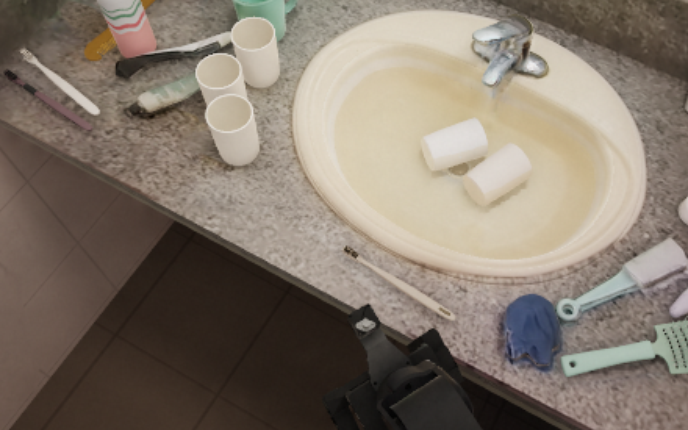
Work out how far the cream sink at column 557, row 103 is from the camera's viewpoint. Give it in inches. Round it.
~44 inches.
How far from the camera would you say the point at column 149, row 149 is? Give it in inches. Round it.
~43 inches.
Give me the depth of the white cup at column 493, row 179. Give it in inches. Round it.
~43 inches.
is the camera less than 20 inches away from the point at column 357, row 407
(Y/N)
N.
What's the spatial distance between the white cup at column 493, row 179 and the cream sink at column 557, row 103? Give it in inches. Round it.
~6 inches.
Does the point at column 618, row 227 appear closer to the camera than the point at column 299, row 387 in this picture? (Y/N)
Y.
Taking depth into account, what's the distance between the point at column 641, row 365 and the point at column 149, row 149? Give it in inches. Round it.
~30 inches.
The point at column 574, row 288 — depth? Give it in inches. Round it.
~38 inches.
